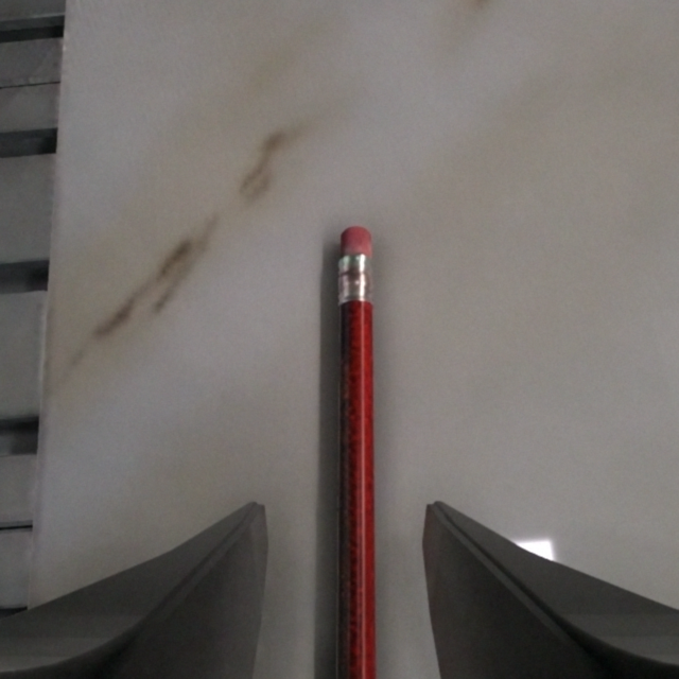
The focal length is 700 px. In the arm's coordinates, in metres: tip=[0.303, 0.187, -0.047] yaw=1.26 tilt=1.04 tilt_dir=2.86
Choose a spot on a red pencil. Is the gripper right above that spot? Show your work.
Red pencil: at (360, 492)
Going straight down, the gripper lands at: (349, 533)
Gap right in the picture ≈ 0.003 m
Gap up in the picture ≈ 0.008 m
Picture right, in the arm's axes = (cos(yaw), sin(yaw)) = (cos(1.26), sin(1.26)) = (0.306, 0.952)
Picture up, in the arm's axes = (-sin(yaw), cos(yaw)) = (-0.952, 0.306)
Move = gap right × picture right + gap up × picture up = 0.003 × (0.306, 0.952) + 0.008 × (-0.952, 0.306) = (-0.007, 0.005) m
Target = tip + move = (0.303, 0.187) + (-0.007, 0.005) = (0.296, 0.192) m
Distance to move = √((-0.007)² + 0.005²) = 0.009 m
Lined up (within 0.02 m)? 0.009 < 0.02, so yes
